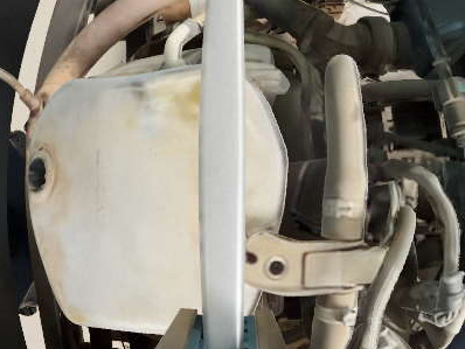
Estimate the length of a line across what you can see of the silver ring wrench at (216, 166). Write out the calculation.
Physical size ≈ 1.0 cm
Edges: (198, 166), (245, 167)
Size in the image = √((245 − 198)² + (167 − 166)²) = 47 px
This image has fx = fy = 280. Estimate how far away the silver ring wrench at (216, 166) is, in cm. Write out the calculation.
Distance from the camera = focal length × physical size / size in the image = 280 × 1.0 / 47 = 6.0 cm
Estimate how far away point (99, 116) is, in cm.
13.5
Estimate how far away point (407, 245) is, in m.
0.11
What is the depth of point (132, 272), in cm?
12.5
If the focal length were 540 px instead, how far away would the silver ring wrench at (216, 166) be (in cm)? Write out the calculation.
Distance from the camera = focal length × physical size / size in the image = 540 × 1.0 / 47 = 11.5 cm
